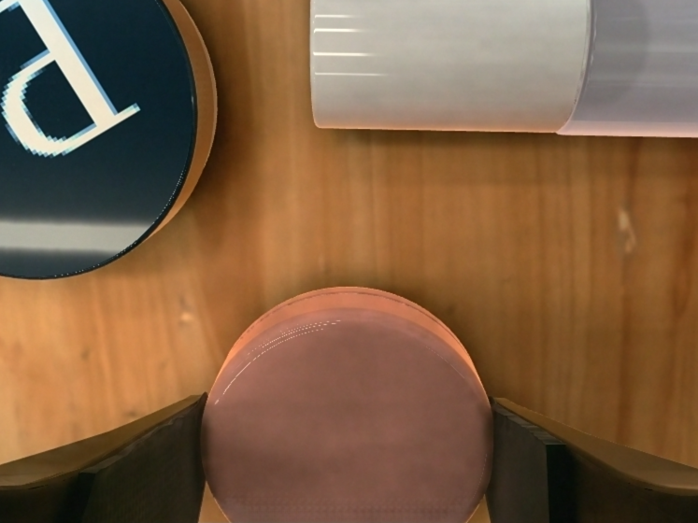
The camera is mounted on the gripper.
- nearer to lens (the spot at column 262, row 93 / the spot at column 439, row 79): The spot at column 439, row 79.
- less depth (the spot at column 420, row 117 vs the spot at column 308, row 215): The spot at column 420, row 117.
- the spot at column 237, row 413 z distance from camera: 126mm.
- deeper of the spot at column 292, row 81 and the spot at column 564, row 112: The spot at column 292, row 81.
